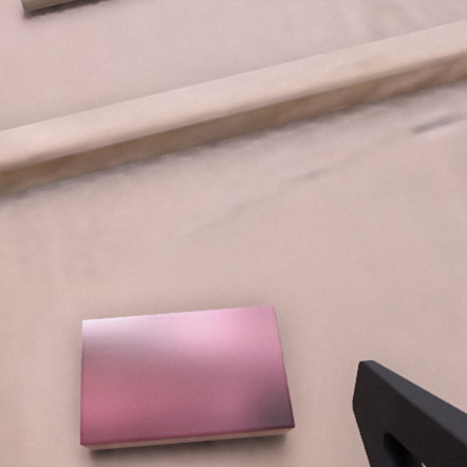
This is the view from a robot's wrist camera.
Width-wise, the eraser comes in at 36 mm.
The maximum extent of the eraser is roughly 58 mm.
